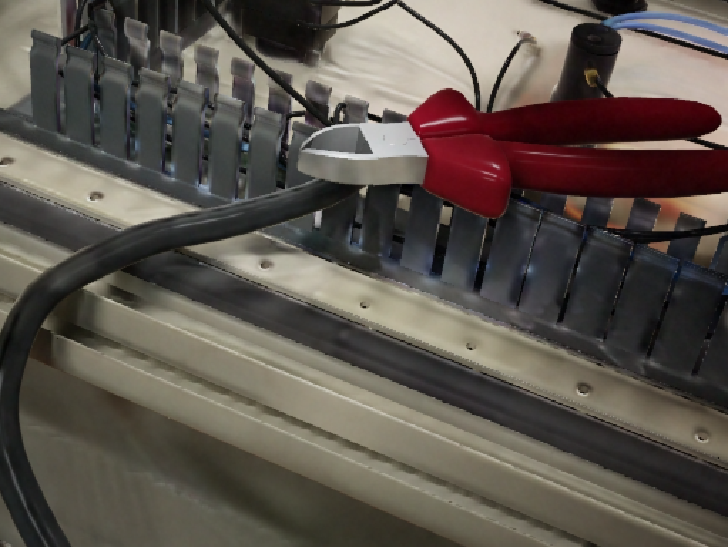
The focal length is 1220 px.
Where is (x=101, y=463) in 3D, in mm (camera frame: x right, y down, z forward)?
(-97, 70, 453)

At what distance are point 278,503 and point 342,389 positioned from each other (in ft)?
0.201

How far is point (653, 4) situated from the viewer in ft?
2.031

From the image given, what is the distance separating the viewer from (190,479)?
43.3 cm

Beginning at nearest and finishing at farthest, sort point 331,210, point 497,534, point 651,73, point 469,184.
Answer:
point 497,534 → point 469,184 → point 331,210 → point 651,73

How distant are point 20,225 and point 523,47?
10.29 inches

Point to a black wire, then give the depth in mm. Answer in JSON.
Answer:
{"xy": [274, 76], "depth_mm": 415}

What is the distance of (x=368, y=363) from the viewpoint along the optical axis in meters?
0.378

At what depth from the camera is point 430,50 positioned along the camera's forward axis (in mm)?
555

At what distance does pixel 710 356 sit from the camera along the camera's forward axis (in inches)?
15.13

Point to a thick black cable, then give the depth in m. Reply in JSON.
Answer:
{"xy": [96, 261], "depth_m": 0.378}

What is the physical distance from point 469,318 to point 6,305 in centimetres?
15.1

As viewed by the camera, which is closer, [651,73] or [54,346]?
[54,346]

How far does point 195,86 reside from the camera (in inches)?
16.38

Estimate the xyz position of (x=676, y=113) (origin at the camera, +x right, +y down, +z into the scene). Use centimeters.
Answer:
(10.6, -5.5, 41.7)

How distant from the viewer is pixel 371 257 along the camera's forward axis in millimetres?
422

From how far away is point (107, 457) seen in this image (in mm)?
449

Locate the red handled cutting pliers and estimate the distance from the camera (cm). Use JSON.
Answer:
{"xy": [552, 158], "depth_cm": 37.9}

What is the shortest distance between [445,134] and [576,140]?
52 mm

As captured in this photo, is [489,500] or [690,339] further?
[690,339]
